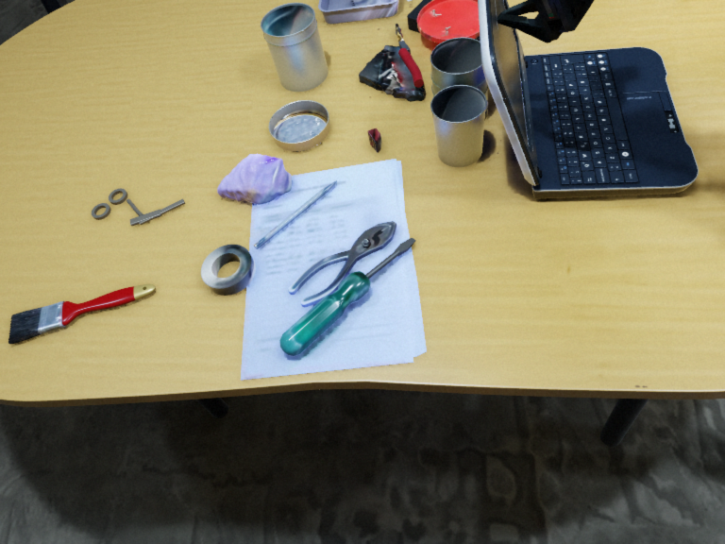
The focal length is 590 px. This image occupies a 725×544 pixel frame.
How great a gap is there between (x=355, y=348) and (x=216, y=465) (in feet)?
2.923

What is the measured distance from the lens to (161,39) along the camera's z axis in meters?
1.095

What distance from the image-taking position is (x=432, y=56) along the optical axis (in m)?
0.794

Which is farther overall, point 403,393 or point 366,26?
point 403,393

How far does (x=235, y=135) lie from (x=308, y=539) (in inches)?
34.74

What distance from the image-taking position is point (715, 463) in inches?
48.75

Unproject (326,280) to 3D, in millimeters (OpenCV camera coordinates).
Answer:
(-45, 11, 733)

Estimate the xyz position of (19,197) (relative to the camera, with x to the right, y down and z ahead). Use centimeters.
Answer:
(-53.4, -11.5, 91.3)

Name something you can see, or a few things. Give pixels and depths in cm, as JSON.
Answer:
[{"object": "round silver tin", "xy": [294, 133], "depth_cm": 89.1}, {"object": "paint brush", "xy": [43, 324], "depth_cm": 75.3}, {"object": "open tin can", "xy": [455, 150], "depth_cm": 77.5}, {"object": "laptop screen", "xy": [494, 47], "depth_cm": 59.7}, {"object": "green handled screwdriver", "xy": [331, 312], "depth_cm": 67.8}, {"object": "pliers", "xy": [378, 235], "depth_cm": 74.8}]

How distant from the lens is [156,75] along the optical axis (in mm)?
1035

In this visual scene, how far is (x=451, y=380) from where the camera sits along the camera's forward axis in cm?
63.7

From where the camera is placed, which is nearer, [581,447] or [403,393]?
[581,447]

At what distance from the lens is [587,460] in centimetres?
128.1

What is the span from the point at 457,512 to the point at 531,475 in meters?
0.182

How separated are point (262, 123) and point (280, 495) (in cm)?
85.8

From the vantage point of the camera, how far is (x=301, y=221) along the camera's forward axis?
0.793m

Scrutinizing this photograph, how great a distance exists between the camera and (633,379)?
607mm

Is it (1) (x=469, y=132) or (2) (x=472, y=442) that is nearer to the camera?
(1) (x=469, y=132)
